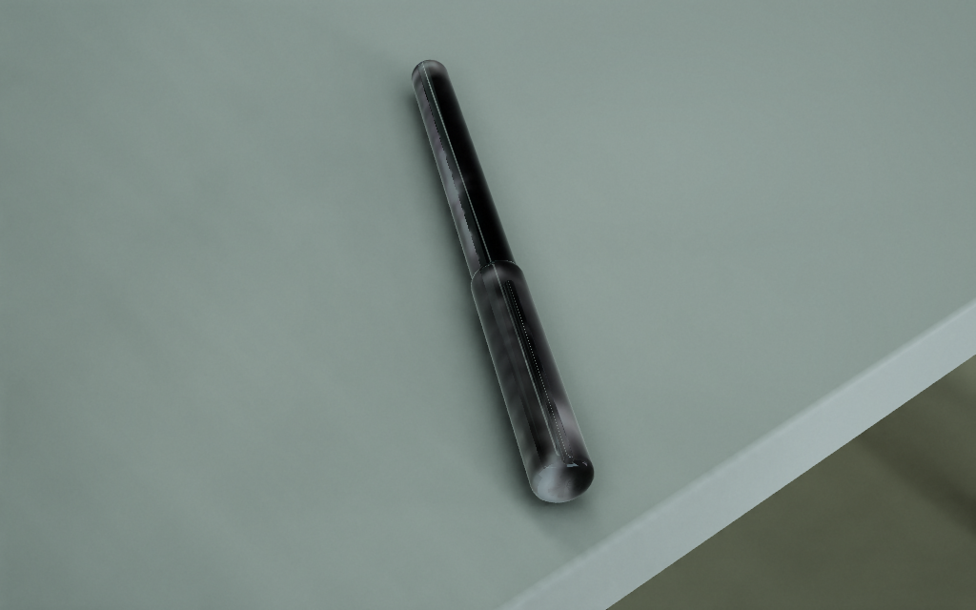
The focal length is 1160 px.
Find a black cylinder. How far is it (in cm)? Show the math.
Location: (509, 299)
Endpoints: (471, 289), (523, 271)
Apparent size = sqrt((523 - 471)**2 + (289 - 271)**2) = 55 px
Physical size ~ 1.3 cm
Depth = focal length * physical size / apparent size = 1160 * 1.3 / 55 = 27.4 cm
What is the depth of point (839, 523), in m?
1.187
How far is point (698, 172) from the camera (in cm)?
31.9
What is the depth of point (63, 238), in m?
0.283
